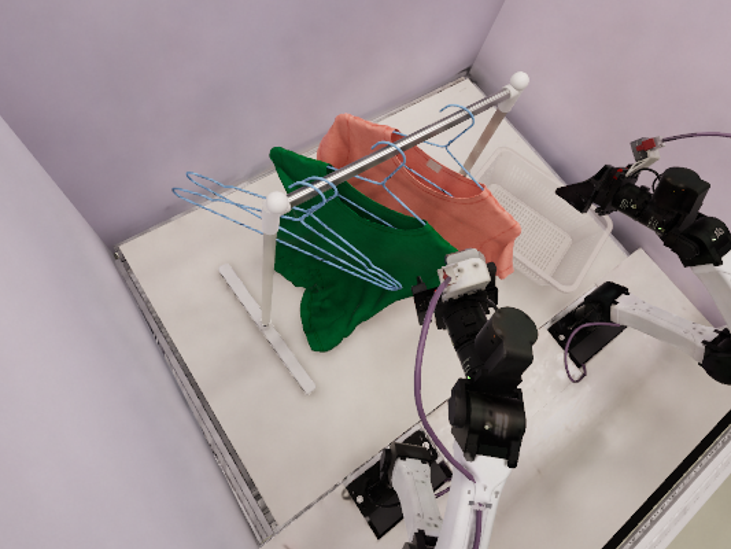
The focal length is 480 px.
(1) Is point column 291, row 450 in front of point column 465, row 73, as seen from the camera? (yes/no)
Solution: yes
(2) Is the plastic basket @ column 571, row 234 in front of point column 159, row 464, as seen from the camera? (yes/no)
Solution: no
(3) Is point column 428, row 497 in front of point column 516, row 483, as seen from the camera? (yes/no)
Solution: yes
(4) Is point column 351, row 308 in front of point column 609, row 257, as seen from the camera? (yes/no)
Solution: yes
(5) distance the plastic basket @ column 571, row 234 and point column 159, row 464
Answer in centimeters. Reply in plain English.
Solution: The Euclidean distance from the plastic basket @ column 571, row 234 to point column 159, row 464 measures 116 cm.
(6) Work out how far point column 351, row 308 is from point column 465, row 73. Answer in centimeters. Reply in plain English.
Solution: The distance separating point column 351, row 308 and point column 465, row 73 is roughly 89 cm.
